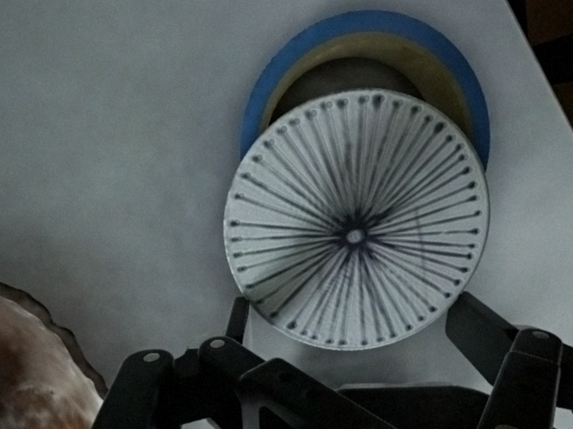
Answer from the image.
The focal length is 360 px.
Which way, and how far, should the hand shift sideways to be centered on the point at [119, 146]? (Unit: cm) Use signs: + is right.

-10.0

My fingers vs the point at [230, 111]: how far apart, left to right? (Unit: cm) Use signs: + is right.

-5.1

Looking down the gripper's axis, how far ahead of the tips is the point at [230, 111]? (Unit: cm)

1.6

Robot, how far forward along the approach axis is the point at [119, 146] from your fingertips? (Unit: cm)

1.6

